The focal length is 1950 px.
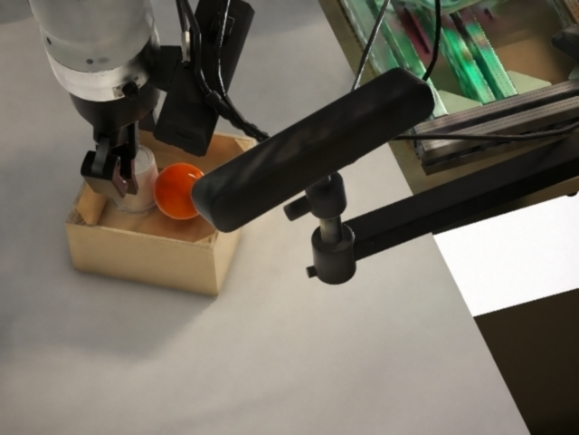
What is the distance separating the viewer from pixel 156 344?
5.375 ft

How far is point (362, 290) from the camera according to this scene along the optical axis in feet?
5.471

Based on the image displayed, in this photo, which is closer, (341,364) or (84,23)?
(84,23)

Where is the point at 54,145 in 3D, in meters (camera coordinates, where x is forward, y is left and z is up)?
(1.794, 0.216, 0.066)

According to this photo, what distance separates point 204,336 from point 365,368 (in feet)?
0.459

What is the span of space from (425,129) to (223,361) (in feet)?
1.307

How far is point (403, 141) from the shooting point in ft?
6.395

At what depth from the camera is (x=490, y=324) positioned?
9.737 ft

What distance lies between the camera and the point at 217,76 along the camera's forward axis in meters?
1.517

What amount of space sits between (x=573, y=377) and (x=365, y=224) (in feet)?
5.241

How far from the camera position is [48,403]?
1603 millimetres

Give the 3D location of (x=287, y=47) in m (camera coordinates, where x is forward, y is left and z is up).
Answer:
(1.865, 0.002, 0.162)

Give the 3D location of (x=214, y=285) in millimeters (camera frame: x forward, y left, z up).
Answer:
(1657, 64, -57)

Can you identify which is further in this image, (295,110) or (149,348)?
(295,110)

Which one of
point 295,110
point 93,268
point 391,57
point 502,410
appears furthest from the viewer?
point 391,57

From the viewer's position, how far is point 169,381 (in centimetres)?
161.3

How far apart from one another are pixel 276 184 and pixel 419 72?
2.380 feet

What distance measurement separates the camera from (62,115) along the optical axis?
1.819 m

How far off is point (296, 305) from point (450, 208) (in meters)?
0.322

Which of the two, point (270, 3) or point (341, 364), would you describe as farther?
point (270, 3)

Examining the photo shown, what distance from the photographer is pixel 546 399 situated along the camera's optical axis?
287.4cm

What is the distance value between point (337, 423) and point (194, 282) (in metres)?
0.184

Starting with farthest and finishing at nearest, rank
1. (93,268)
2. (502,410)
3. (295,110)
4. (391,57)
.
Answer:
1. (391,57)
2. (295,110)
3. (93,268)
4. (502,410)
